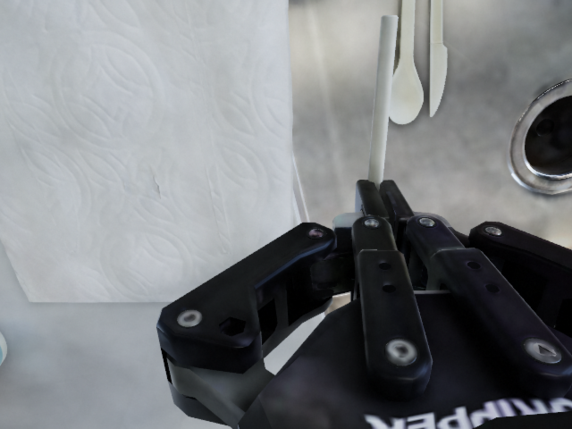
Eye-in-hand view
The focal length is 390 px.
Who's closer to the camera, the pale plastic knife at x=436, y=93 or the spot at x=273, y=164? The spot at x=273, y=164
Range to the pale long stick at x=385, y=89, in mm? Around 142 mm
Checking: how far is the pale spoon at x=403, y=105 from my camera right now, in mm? Around 373 mm
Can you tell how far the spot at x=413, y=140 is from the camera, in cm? Around 39.2 cm
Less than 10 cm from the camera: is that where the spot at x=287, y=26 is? No
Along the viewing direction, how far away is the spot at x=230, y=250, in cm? Around 24.8 cm
